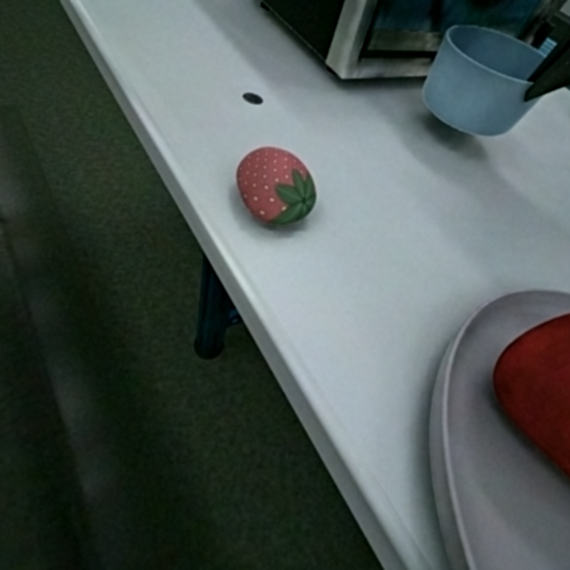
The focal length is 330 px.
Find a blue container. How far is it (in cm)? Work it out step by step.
Position in the image: (490, 75)
Endpoints: (433, 61), (535, 104)
Size in pixels = sqrt((535 - 433)^2 + (104 - 61)^2) = 111 px
Actual size ≈ 10.0 cm
Distance from the camera = focal length * actual size / size in pixels = 330 * 10.0 / 111 = 29.7 cm
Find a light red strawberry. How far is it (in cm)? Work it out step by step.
Position in the image: (259, 180)
Endpoints: (257, 148), (294, 222)
Size in pixels = sqrt((294 - 257)^2 + (222 - 148)^2) = 83 px
Actual size ≈ 5.4 cm
Distance from the camera = focal length * actual size / size in pixels = 330 * 5.4 / 83 = 21.5 cm
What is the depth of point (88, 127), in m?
1.075
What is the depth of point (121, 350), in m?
0.718
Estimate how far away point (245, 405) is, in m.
0.720
